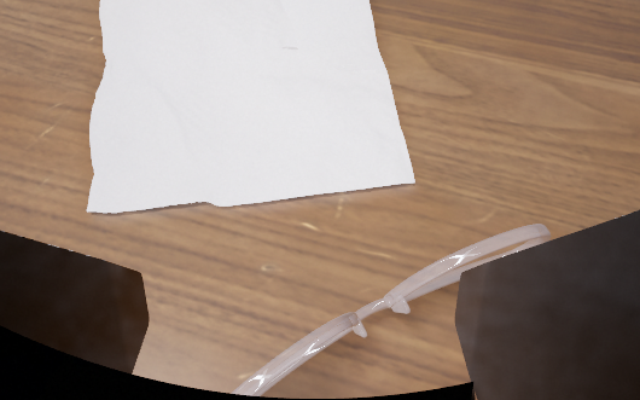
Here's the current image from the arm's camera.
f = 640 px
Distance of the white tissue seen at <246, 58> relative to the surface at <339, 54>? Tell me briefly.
Close to 45 millimetres.
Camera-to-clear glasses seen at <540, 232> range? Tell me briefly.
Looks like 206 millimetres.
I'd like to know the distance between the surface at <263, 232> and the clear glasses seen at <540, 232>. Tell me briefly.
Around 109 millimetres, point to point.
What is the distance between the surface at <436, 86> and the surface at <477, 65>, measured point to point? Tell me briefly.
24 millimetres
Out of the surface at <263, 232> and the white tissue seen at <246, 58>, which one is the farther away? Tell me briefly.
The white tissue seen at <246, 58>, it's more distant.
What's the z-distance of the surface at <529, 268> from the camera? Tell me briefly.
The depth is 80 millimetres.
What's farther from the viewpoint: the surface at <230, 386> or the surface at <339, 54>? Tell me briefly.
It would be the surface at <339, 54>.
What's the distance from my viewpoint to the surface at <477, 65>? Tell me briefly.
304 millimetres or so.
